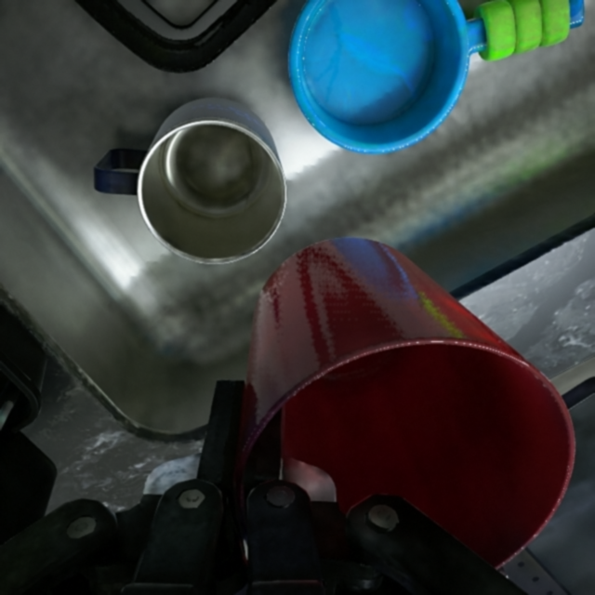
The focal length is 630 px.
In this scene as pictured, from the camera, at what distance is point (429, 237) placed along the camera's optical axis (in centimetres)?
48.5

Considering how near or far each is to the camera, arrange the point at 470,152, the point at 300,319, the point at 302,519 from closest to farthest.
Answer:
1. the point at 302,519
2. the point at 300,319
3. the point at 470,152

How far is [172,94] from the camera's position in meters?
0.447

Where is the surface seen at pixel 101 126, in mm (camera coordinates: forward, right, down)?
(452, -139, -122)

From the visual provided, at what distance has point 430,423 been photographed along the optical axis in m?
0.196

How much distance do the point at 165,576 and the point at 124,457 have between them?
1.051 feet

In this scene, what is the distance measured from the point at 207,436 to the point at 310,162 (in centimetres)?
36.5

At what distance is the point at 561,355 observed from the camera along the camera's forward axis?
0.401 m

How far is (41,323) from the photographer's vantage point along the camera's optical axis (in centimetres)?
38.6

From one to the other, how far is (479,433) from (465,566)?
0.077 m

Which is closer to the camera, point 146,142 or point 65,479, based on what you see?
point 65,479

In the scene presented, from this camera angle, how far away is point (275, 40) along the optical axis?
0.439m

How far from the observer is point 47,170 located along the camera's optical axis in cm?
45.9

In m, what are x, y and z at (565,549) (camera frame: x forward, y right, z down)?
(0.541, 0.229, 0.215)

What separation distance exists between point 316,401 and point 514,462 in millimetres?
72

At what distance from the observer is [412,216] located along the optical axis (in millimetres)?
496

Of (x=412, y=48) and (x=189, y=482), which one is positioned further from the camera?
(x=412, y=48)
